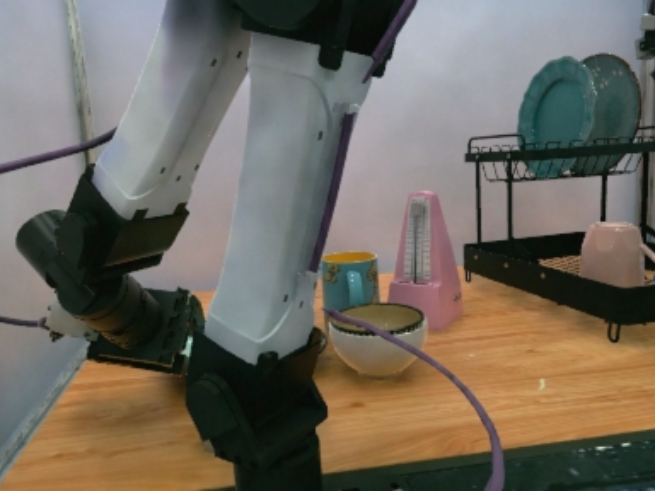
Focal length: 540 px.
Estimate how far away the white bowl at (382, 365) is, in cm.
62.8
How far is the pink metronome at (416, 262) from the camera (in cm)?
81.9
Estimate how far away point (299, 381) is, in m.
0.380
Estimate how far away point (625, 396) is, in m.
0.558
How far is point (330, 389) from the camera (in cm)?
62.4
